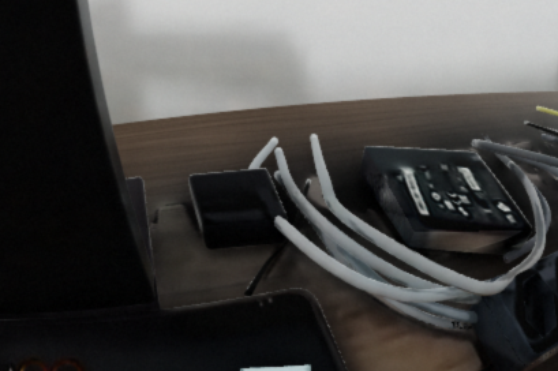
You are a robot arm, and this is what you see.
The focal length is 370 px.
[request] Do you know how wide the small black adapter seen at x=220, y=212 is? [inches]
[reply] roughly 1.9 inches
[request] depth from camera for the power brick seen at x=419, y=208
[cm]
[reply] I'd say 19.9 centimetres.
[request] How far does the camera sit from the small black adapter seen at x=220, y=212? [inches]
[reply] About 7.6 inches.
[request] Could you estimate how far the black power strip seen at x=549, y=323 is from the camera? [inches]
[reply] It's 4.8 inches away.
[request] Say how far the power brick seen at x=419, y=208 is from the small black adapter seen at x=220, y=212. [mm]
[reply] Around 114 millimetres, point to point.
